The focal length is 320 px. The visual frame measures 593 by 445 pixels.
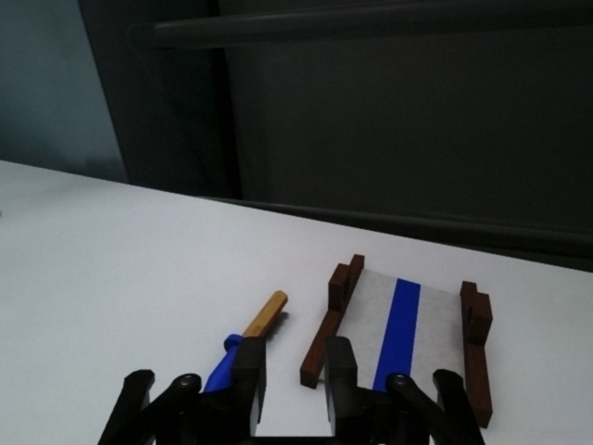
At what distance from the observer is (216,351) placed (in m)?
0.202

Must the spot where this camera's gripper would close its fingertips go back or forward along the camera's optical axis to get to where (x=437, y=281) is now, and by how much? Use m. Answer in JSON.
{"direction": "forward", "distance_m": 0.147}

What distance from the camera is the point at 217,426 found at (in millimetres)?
77

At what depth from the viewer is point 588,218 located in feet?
2.600

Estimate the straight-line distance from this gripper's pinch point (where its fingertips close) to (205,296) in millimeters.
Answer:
159

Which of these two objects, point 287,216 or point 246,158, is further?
point 246,158

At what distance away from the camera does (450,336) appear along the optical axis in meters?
0.200

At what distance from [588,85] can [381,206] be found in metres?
0.529

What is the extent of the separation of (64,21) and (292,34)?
424mm

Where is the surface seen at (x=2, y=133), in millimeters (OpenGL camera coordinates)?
(-715, 218, -785)

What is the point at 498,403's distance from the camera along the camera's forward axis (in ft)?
0.538

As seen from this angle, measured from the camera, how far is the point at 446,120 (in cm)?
80.4

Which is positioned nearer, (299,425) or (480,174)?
(299,425)

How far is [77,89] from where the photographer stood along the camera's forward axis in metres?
0.653

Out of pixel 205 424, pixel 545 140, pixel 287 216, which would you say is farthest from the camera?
pixel 545 140

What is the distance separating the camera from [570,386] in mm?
171

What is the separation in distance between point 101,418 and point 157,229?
22.3cm

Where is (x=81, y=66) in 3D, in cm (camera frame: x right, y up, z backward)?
(-41.9, 30.4, -62.6)

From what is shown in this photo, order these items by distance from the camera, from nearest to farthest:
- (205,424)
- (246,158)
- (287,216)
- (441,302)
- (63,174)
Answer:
(205,424)
(441,302)
(287,216)
(63,174)
(246,158)

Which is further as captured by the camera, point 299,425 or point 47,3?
point 47,3

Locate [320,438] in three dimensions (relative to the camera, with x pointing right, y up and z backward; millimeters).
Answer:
(5, -41, -60)

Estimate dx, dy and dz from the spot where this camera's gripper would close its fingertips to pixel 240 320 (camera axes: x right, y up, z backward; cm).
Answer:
(-3.9, -2.2, -11.7)

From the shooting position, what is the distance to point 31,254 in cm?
32.2

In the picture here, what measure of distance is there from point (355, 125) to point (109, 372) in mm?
824

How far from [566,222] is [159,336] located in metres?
0.992

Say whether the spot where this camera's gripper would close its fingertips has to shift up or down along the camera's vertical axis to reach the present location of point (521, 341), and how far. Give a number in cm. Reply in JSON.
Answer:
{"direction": "down", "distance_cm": 2.8}

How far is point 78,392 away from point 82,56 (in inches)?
26.12
